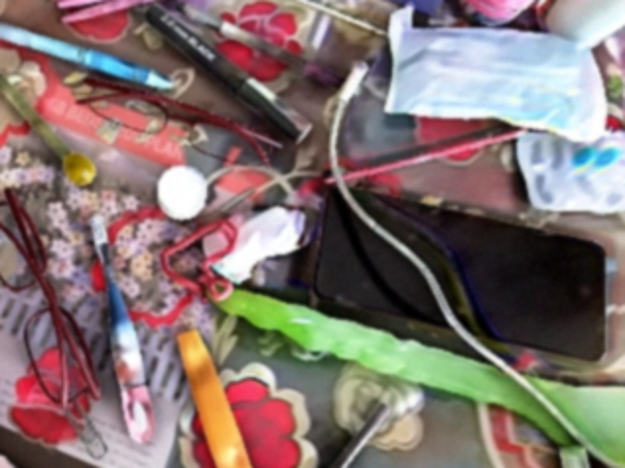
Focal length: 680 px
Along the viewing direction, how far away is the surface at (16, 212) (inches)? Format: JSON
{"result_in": 14.9}
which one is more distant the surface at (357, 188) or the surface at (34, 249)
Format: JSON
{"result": "surface at (357, 188)"}
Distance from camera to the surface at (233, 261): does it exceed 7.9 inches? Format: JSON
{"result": true}
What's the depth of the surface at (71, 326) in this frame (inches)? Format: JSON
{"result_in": 15.3}
